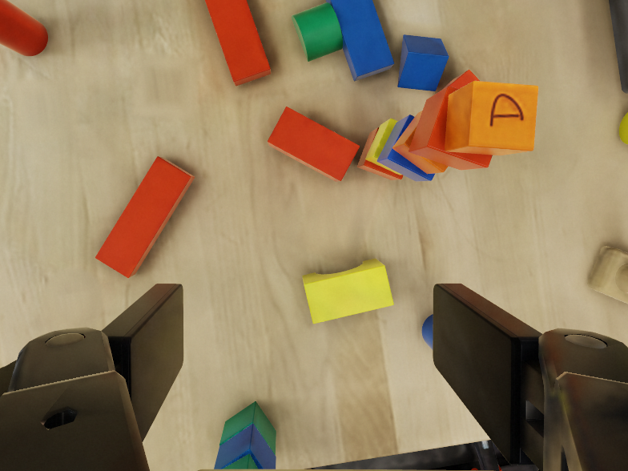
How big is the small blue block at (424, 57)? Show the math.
Actual size ≈ 4.1 cm
Edges: (421, 89), (427, 37)
Size in the image = √((427 - 421)² + (89 - 37)²) = 52 px
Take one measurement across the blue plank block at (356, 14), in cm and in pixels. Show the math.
Actual size ≈ 2.9 cm
Edges: (338, 21), (375, 8)
Size in the image = √((375 - 338)² + (21 - 8)²) = 39 px
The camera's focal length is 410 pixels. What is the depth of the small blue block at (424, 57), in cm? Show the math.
Distance = focal length × actual size / size in the image = 410 × 4.1 / 52 = 32.3 cm
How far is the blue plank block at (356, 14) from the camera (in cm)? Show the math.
Distance = focal length × actual size / size in the image = 410 × 2.9 / 39 = 30.5 cm
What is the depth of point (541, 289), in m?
0.32
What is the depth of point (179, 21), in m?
0.32
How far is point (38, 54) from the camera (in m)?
0.32
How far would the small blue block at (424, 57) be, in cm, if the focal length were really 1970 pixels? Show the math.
Distance = focal length × actual size / size in the image = 1970 × 4.1 / 52 = 155.3 cm
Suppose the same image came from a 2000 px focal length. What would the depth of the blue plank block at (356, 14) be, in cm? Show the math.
Distance = focal length × actual size / size in the image = 2000 × 2.9 / 39 = 148.7 cm
